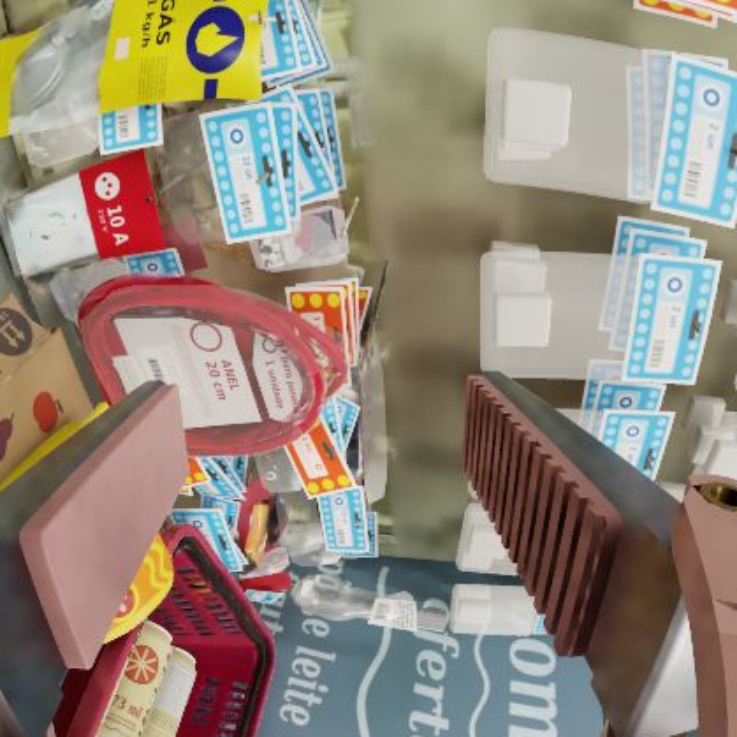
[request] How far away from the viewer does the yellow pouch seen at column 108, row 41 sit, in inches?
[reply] About 11.4 inches from the camera.
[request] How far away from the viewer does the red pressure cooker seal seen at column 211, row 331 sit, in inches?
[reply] About 15.0 inches from the camera.
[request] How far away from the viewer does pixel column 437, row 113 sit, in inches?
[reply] About 17.9 inches from the camera.
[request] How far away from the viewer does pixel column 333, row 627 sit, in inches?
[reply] About 28.9 inches from the camera.
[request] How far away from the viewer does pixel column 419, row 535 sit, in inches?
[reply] About 31.6 inches from the camera.
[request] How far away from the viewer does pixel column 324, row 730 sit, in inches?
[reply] About 23.3 inches from the camera.
